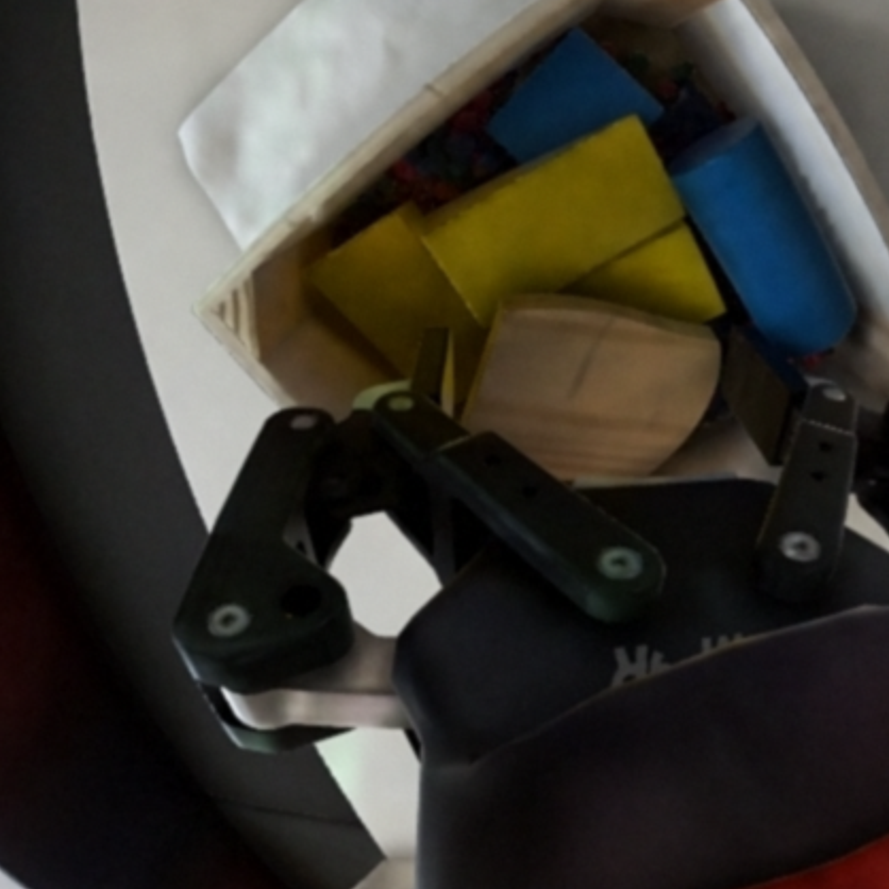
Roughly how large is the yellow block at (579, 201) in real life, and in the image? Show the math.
Real size ~ 6.0 cm
Endpoints: (448, 276), (658, 156)
Size in the image = sqrt((658 - 448)**2 + (276 - 156)**2) = 242 px
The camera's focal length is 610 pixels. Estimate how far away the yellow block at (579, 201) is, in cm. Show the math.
Depth = focal length * real size / size in the image = 610 * 6.0 / 242 = 15.1 cm
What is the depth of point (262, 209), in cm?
17.6
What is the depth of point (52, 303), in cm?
48.2
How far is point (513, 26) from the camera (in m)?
0.098
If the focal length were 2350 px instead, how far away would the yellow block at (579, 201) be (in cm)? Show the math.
Depth = focal length * real size / size in the image = 2350 * 6.0 / 242 = 58.3 cm
